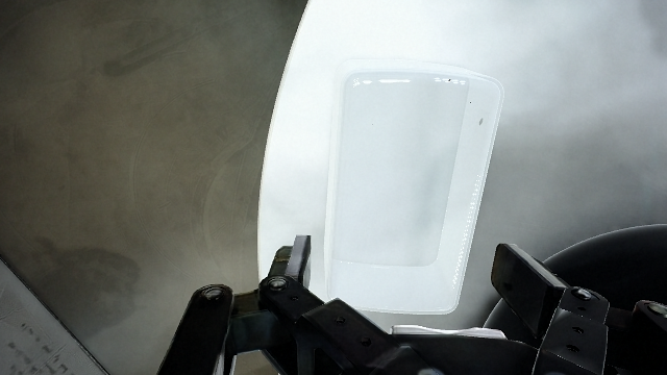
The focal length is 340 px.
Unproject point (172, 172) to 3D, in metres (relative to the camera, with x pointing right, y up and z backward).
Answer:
(-0.469, 0.044, -1.000)

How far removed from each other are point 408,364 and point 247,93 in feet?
3.058

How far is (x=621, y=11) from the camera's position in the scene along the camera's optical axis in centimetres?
20.2

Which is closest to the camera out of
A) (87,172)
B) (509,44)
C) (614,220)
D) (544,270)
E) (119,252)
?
(544,270)

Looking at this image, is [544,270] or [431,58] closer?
[544,270]

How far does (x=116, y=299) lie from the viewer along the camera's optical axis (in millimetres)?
1151

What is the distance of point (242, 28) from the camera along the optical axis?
871mm

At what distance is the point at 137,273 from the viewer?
111.6 centimetres

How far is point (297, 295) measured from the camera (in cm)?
10.5

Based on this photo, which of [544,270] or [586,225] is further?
[586,225]

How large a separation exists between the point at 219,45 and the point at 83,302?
97.3cm

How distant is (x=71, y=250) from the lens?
109.5 cm

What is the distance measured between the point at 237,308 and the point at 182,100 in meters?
0.951

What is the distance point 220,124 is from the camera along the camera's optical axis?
3.121 feet

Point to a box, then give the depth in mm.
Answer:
(419,124), 163 mm

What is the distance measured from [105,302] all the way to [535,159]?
135.5 centimetres

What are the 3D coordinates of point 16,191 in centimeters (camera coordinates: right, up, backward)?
(-95.5, -1.1, -103.3)

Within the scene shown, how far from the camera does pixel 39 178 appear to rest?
3.340 feet
